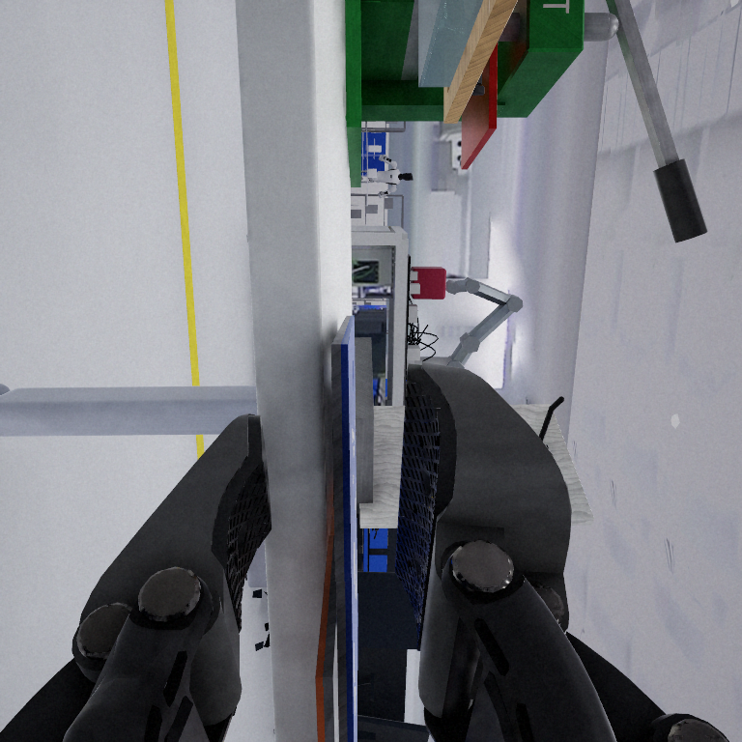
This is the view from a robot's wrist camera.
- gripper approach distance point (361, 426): 24.1 centimetres.
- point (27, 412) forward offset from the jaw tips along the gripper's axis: 23.2 centimetres.
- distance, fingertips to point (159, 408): 34.1 centimetres.
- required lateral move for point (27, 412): Left.
